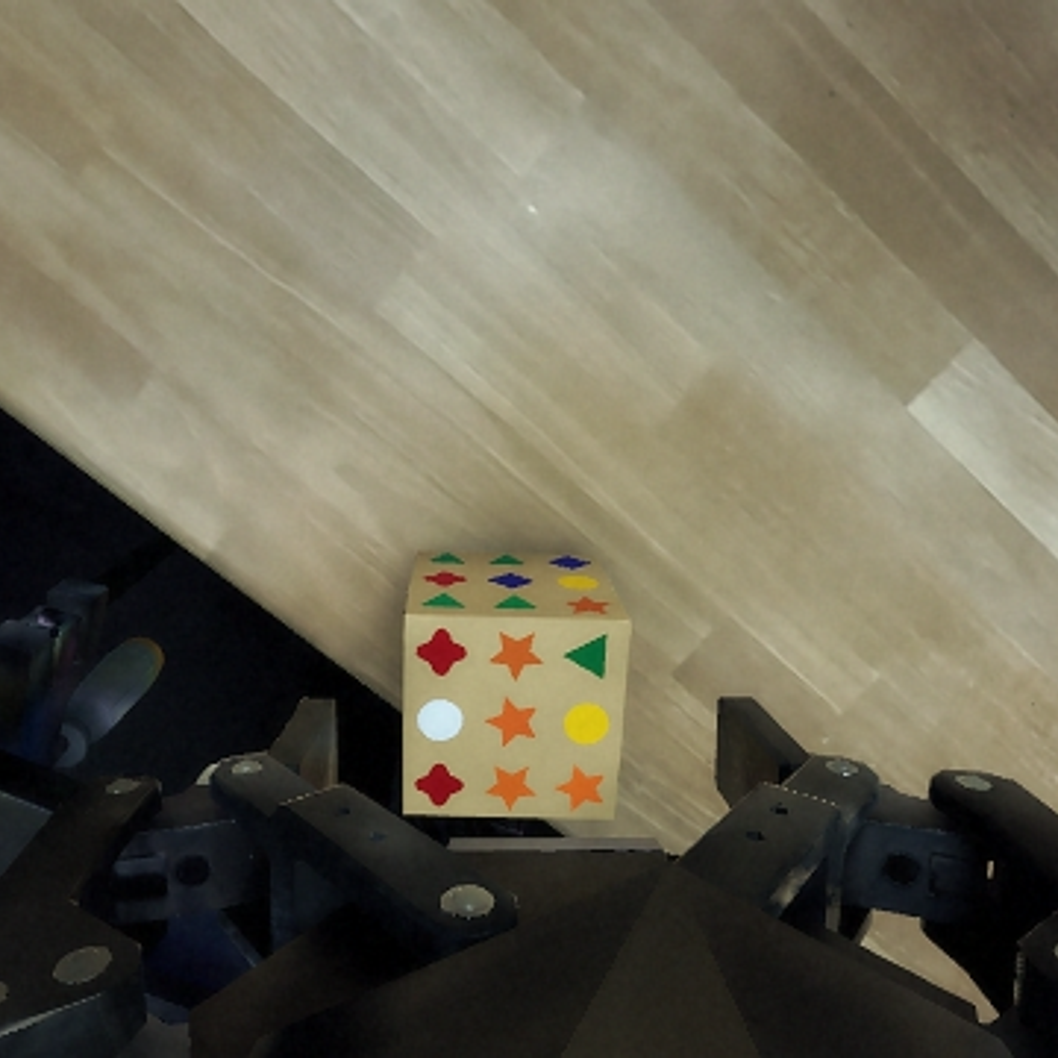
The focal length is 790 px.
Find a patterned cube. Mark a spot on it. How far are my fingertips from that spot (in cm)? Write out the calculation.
Where the fingertips would meet: pixel (523, 720), depth ≈ 19.1 cm
Patterned cube: pixel (483, 648), depth ≈ 19.5 cm
Ahead = object depth - fingertip depth = 19.5 - 19.1 = 0.4 cm
Right of the fingertips ≈ -1.0 cm
Down from the fingertips ≈ -1.7 cm
Straight-line distance = √(ahead² + right² + down²) = √(0.4² + (-1.0)² + (-1.7)²) = 2.0 cm
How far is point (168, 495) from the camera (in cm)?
24.3
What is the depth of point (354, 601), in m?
0.25
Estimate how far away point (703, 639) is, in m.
0.26
